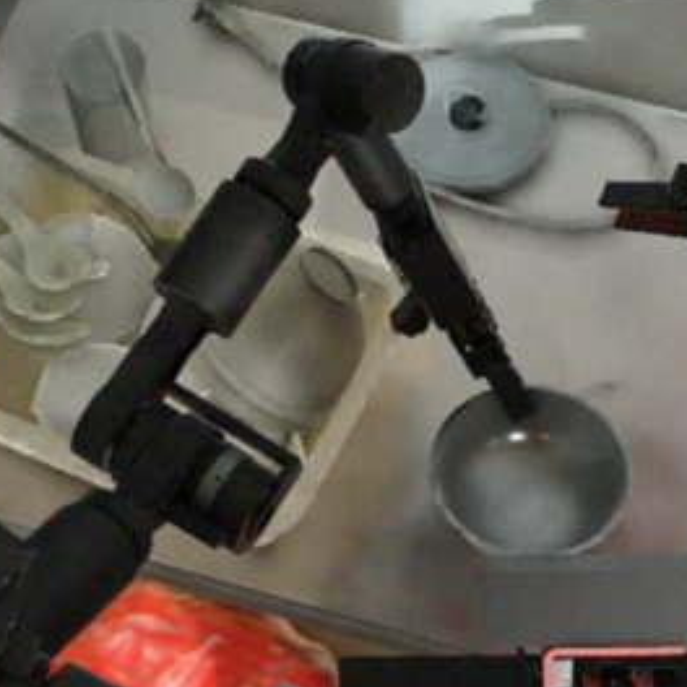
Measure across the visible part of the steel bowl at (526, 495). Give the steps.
Actual span ≈ 16.8 cm
Opposite edges: (429, 472), (631, 465)
Span in pixels = √((631 − 429)² + (472 − 465)²) = 202 px
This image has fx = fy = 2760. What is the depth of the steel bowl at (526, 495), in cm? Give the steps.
Distance from the camera = focal length × actual span / span in pixels = 2760 × 16.8 / 202 = 229.5 cm
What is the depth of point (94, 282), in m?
2.38
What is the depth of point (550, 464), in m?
2.34
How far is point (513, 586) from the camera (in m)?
1.49
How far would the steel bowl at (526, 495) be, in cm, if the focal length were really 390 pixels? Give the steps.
Distance from the camera = focal length × actual span / span in pixels = 390 × 16.8 / 202 = 32.4 cm
